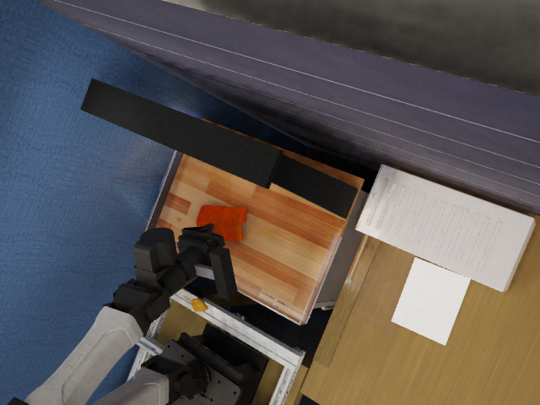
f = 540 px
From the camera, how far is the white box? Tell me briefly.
The camera depth at the white box is 0.978 meters.
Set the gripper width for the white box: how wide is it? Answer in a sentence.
The span of the white box from edge to edge is 0.135 meters.
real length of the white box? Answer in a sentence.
The longest visible dimension of the white box is 0.285 meters.
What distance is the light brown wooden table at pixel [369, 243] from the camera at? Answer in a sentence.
Seen from the camera, the light brown wooden table at pixel [369, 243] lies at a depth of 1.145 meters.
